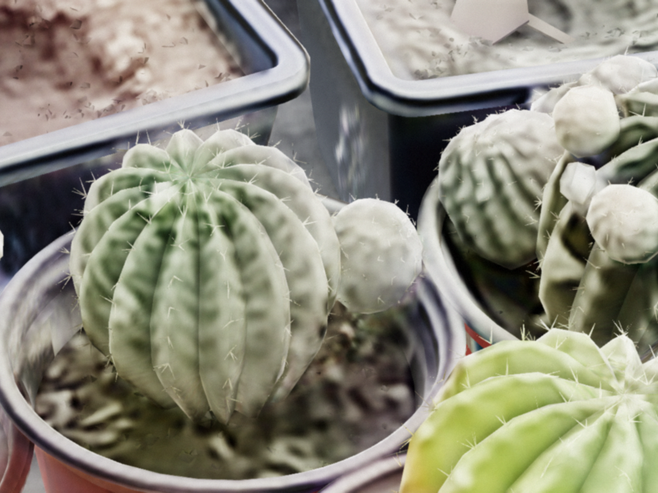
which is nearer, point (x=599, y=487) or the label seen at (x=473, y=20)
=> Point (x=599, y=487)
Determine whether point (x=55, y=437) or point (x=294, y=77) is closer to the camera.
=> Point (x=55, y=437)
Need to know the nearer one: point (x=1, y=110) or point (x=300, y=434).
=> Point (x=300, y=434)
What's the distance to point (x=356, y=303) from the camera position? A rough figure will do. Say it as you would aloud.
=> Fifty-six centimetres
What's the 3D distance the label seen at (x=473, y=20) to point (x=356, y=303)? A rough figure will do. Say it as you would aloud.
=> Fourteen centimetres
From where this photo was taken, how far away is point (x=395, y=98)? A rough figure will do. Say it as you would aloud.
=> Sixty centimetres
